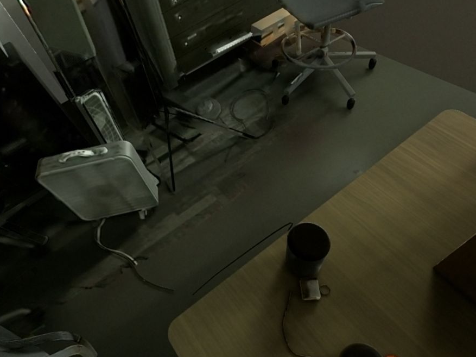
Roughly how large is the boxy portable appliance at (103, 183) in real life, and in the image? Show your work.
Physical span ≈ 53.5 cm
Opposite edges: (52, 195), (149, 174)
Span in pixels = √((149 − 52)² + (195 − 174)²) = 99 px
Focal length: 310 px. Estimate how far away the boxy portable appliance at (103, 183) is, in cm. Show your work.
Depth = focal length × physical span ÷ span in pixels = 310 × 53.5 ÷ 99 = 167.5 cm
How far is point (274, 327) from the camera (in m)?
0.818
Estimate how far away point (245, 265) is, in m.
0.917
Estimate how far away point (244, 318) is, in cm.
84.2
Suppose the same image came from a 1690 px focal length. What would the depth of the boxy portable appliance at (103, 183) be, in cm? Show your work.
Depth = focal length × physical span ÷ span in pixels = 1690 × 53.5 ÷ 99 = 913.3 cm
